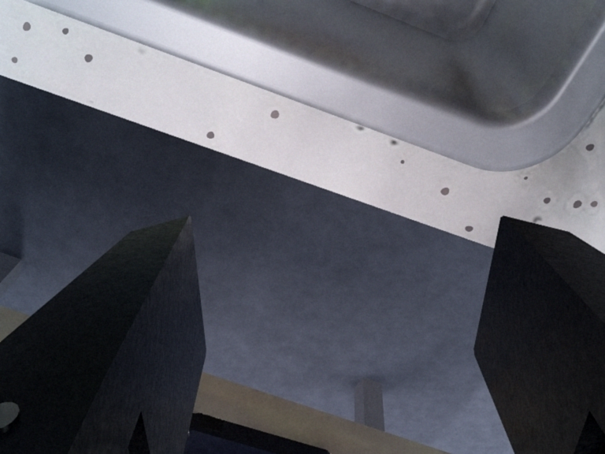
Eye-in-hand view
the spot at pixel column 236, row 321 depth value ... 36.0 inches
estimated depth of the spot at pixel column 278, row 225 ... 31.2 inches
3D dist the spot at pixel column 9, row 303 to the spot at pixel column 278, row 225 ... 21.7 inches
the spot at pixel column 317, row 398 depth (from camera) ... 39.9 inches
